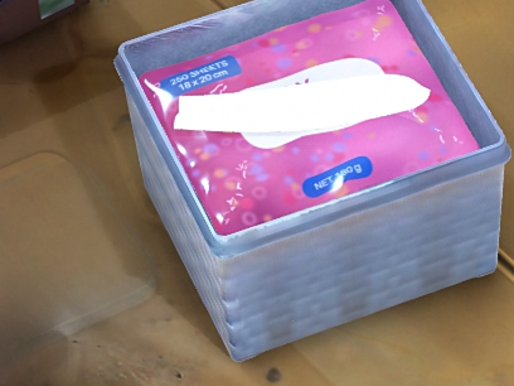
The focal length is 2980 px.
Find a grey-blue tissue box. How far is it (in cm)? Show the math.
Location: (326, 288)
Edge pixels: (157, 210), (479, 96)
Size in the image = √((479 - 157)² + (210 - 96)²) = 342 px
Actual size ≈ 15.1 cm
Distance = focal length · actual size / size in the image = 2980 · 15.1 / 342 = 131.6 cm
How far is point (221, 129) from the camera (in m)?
1.24
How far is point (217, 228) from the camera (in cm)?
123.2
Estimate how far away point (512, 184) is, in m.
1.34
